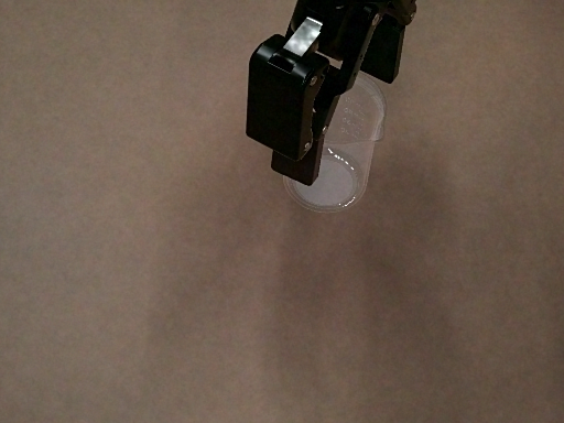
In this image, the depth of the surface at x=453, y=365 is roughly 29.9 in.
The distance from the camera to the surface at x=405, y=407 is 29.3 in.
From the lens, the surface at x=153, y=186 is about 31.9 in away.
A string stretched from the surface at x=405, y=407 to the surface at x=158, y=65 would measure 9.5 in.
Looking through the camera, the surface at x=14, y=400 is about 28.8 in away.
